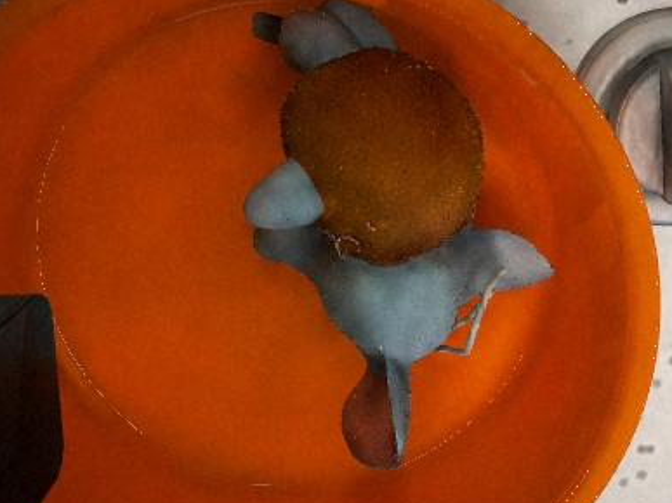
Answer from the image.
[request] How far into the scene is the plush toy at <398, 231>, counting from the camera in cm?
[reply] ~20.3 cm
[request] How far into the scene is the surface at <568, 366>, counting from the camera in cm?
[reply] ~24.1 cm
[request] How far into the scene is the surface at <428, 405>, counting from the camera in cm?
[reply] ~26.5 cm
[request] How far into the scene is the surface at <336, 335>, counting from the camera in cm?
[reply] ~26.0 cm
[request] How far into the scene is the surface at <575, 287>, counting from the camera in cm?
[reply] ~23.9 cm
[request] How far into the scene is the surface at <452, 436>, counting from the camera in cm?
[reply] ~26.7 cm
